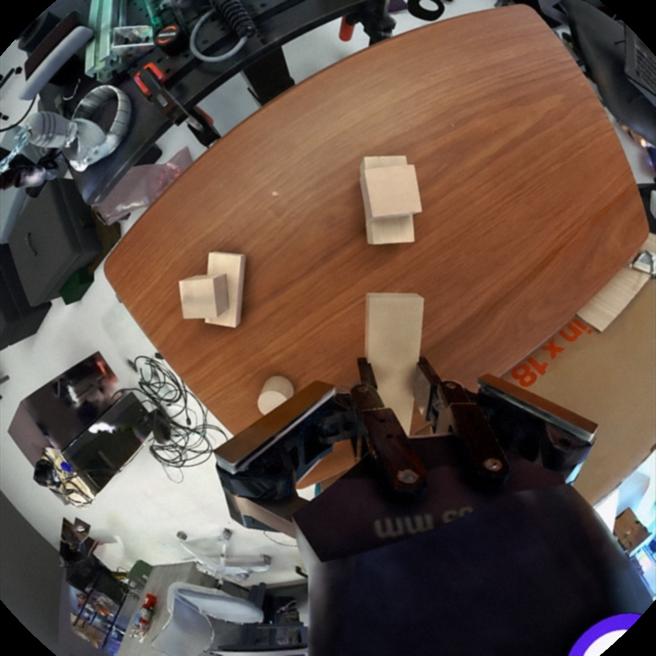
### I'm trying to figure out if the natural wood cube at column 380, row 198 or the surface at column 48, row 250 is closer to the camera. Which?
That's the natural wood cube at column 380, row 198.

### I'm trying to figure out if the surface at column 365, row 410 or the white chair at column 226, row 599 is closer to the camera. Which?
That's the surface at column 365, row 410.

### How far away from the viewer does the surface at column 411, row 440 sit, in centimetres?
I'd say 9.2 cm.

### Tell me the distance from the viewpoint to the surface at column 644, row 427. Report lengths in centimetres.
13.8 cm from the camera.

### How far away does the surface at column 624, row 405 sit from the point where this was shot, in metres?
Around 0.166 m.

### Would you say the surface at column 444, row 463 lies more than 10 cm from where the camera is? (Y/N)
N

